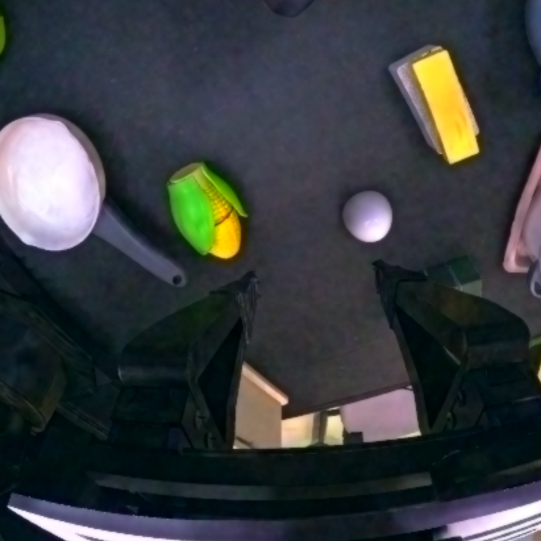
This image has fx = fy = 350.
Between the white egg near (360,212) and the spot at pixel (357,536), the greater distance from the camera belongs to the white egg near (360,212).
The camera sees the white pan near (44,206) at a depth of 265 mm.
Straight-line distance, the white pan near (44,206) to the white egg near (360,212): 273 mm.
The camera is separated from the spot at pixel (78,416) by 502 mm.
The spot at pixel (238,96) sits 218 mm from the camera.
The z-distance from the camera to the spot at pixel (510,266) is 280 mm.
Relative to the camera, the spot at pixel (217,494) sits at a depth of 63 mm.
